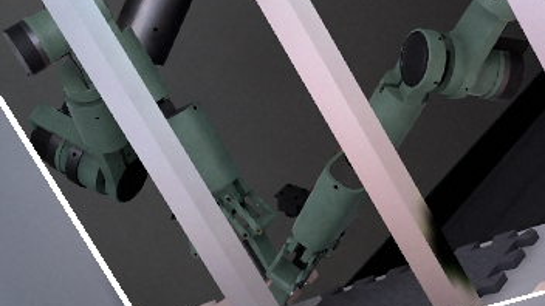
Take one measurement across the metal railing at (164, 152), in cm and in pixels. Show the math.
Actual size ~ 2.3 cm
Edges: (144, 165), (179, 143)
Apparent size = sqrt((179 - 144)**2 + (165 - 143)**2) = 41 px
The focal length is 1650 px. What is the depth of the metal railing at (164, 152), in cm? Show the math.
Depth = focal length * actual size / apparent size = 1650 * 2.3 / 41 = 92.6 cm
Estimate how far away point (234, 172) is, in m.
1.771
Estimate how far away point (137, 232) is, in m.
3.100
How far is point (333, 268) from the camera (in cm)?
352.3
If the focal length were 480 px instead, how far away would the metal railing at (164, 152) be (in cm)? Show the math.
Depth = focal length * actual size / apparent size = 480 * 2.3 / 41 = 26.9 cm
